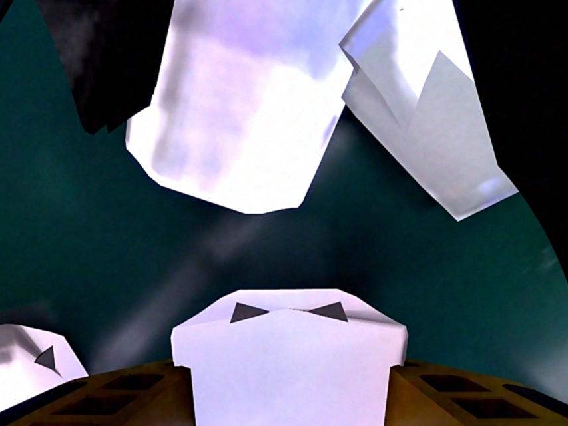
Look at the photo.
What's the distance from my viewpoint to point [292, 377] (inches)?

2.5 in from the camera.

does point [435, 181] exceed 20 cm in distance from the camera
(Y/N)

N

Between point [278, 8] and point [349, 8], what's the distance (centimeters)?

I get 2.3 cm.

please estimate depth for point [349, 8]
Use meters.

About 0.082 m.

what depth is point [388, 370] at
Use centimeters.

Around 7.1 cm.

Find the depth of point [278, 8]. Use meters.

I'd say 0.079 m.

